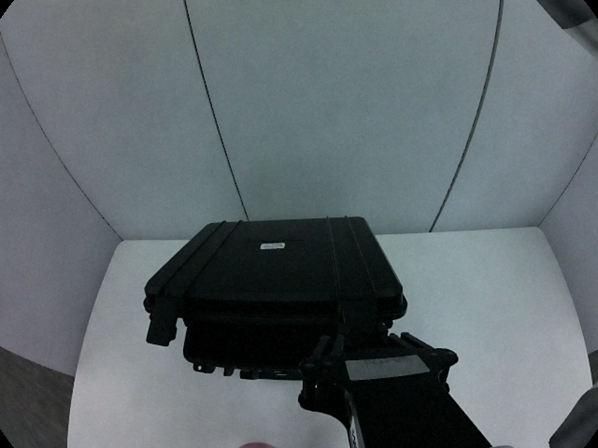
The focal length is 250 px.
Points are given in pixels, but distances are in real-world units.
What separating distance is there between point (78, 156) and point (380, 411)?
608mm

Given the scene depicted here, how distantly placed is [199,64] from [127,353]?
1.754 feet

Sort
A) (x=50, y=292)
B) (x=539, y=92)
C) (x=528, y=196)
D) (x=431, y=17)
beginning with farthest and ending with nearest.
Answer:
(x=528, y=196) → (x=50, y=292) → (x=539, y=92) → (x=431, y=17)

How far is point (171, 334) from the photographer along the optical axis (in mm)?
182

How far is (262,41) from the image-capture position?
246 mm

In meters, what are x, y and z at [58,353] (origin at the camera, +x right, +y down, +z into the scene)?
(-0.532, 0.286, 0.313)

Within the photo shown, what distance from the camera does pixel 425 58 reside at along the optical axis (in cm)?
24.5

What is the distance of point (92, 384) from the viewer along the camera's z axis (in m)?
0.32

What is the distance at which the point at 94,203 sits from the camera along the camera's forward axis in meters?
0.47

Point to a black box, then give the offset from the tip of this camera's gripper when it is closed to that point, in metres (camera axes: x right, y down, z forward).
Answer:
[300,292], offset (-0.046, -0.027, 0.032)

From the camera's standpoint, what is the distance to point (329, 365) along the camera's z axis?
0.11 metres

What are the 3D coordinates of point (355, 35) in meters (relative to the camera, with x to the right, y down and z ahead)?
(0.068, -0.227, 0.235)

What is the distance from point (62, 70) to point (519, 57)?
2.348ft

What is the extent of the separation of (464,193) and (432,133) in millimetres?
177

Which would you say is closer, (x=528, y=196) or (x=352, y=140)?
(x=352, y=140)

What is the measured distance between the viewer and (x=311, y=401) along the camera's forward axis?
0.360ft

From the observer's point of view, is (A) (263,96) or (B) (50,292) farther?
(B) (50,292)

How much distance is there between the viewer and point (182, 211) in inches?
19.48
